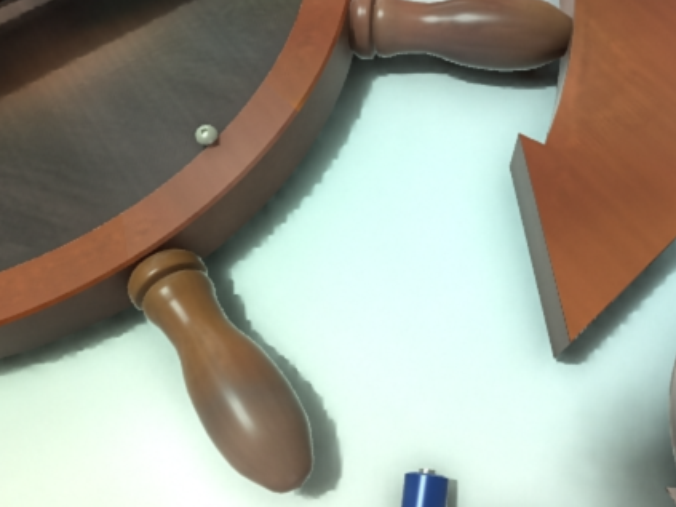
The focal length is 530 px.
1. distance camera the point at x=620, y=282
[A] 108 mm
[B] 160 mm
[B] 160 mm
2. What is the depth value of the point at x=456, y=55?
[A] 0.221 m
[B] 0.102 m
[A] 0.221 m
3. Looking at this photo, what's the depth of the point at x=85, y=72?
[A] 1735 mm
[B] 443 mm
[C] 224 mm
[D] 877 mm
[C] 224 mm
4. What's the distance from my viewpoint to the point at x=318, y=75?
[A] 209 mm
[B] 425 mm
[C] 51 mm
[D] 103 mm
[A] 209 mm
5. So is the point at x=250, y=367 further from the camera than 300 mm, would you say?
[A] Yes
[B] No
[B] No
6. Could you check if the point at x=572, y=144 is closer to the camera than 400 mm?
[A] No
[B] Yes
[B] Yes
